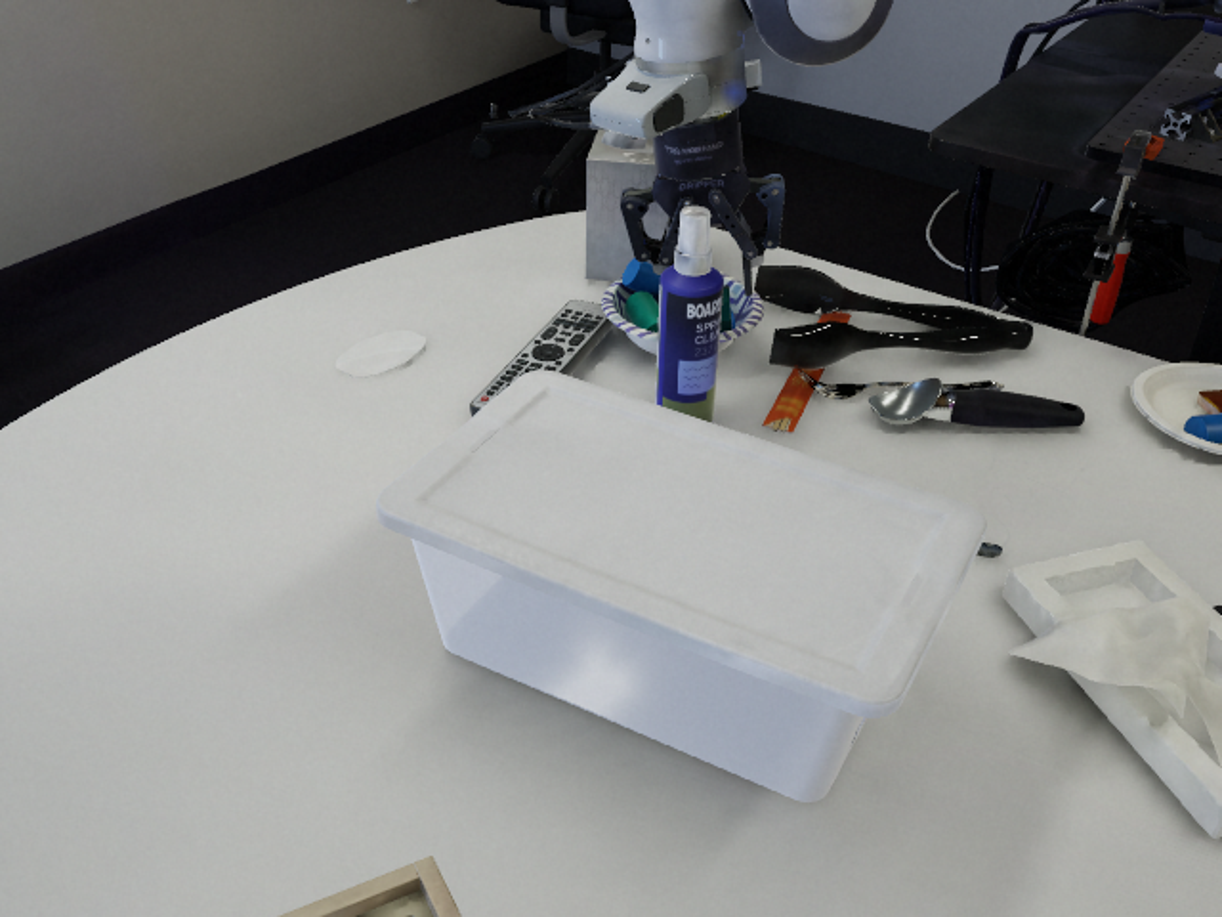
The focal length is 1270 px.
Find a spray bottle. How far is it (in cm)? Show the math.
Location: (694, 337)
Opposite edges: (657, 340), (719, 344)
Size in pixels = √((719 - 657)² + (344 - 340)²) = 62 px
Physical size ≈ 5.1 cm
Distance = focal length · physical size / size in pixels = 1270 · 5.1 / 62 = 104.5 cm
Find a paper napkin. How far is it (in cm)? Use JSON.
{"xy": [1152, 644], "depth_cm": 83.0}
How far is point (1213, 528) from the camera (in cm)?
98.0
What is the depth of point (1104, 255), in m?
1.161
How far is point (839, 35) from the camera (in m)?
0.888
